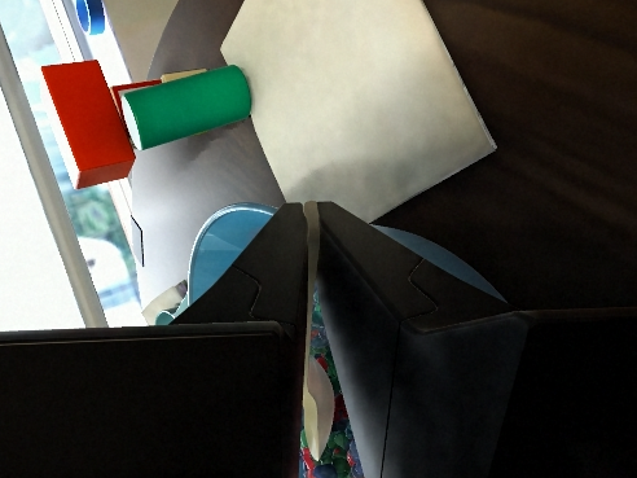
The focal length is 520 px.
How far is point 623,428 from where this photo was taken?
0.041m

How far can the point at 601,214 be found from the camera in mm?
149

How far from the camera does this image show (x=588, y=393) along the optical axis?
41 millimetres

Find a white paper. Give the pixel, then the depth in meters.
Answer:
(372, 80), 0.194 meters

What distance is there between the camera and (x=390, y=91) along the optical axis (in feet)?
0.622

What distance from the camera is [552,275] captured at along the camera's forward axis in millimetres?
166

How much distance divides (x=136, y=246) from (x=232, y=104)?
31.3 centimetres

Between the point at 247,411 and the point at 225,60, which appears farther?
the point at 225,60

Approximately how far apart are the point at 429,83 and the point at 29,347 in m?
0.164

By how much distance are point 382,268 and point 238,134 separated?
234 millimetres

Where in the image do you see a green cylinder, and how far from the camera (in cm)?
(157, 115), 24.1 cm

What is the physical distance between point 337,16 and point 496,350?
0.183 meters

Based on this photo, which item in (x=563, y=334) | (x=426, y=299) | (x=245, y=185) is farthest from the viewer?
(x=245, y=185)

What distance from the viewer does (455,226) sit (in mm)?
190

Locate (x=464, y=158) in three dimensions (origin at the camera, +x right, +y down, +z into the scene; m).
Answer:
(0.047, -0.026, 0.174)

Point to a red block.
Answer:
(95,137)

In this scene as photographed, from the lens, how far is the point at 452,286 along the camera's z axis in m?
0.069

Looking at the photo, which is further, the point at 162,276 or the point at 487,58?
the point at 162,276

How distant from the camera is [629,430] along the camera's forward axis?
40mm

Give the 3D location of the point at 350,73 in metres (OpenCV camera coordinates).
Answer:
(0.012, -0.064, 0.201)
